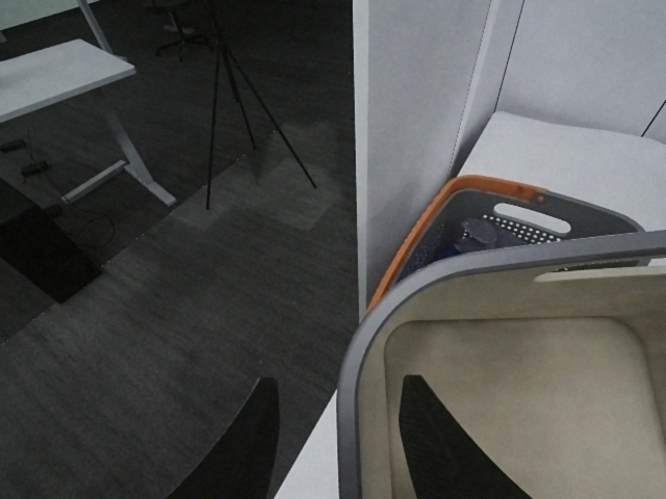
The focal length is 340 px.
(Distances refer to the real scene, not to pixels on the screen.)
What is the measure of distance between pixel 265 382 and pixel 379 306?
45 mm

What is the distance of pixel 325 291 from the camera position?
153.3 centimetres

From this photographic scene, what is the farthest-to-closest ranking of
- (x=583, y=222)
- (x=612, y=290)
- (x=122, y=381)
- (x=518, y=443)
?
(x=122, y=381) → (x=583, y=222) → (x=518, y=443) → (x=612, y=290)

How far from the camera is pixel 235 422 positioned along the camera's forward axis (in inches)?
3.54

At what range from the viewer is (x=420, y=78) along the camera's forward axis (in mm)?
480

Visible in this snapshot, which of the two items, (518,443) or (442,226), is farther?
(442,226)

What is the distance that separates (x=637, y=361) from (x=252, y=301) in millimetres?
1395

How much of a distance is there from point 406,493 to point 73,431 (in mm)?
1431

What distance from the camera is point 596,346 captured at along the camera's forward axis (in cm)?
28.7

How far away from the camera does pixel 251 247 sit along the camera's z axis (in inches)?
68.59

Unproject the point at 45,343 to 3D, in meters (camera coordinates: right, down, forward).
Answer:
(-1.243, 0.407, 1.452)

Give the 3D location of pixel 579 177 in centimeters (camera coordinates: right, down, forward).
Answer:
(59.1, -17.4, 80.7)

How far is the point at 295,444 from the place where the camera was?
1.14 meters

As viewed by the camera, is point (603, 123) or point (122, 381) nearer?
point (603, 123)

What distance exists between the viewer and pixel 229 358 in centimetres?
135.3

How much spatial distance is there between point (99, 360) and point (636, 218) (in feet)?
5.95

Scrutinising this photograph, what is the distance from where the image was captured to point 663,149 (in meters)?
0.86

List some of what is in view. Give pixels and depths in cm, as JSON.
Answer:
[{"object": "tripod", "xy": [224, 50], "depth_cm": 154.9}]
